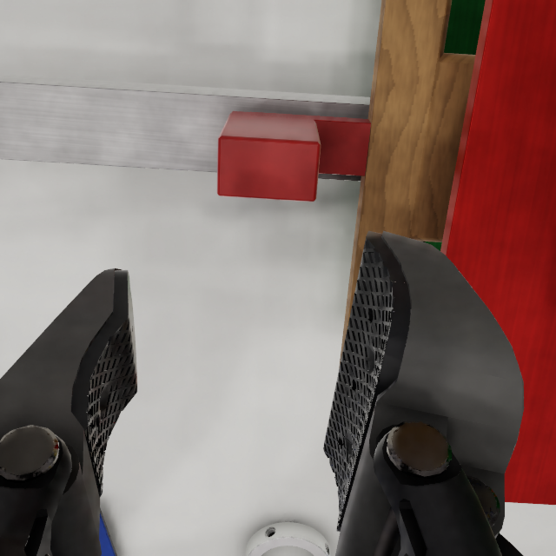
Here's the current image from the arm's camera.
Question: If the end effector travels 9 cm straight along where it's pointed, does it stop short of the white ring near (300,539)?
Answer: no

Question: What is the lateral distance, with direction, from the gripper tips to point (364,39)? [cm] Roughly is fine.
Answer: right 4 cm

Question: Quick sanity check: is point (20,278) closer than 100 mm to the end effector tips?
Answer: no

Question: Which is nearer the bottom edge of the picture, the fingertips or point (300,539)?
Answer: point (300,539)

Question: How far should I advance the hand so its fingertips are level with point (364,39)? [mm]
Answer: 151 mm

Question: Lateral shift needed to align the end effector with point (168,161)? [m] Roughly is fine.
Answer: left 0.03 m

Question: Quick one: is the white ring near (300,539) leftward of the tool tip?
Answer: no

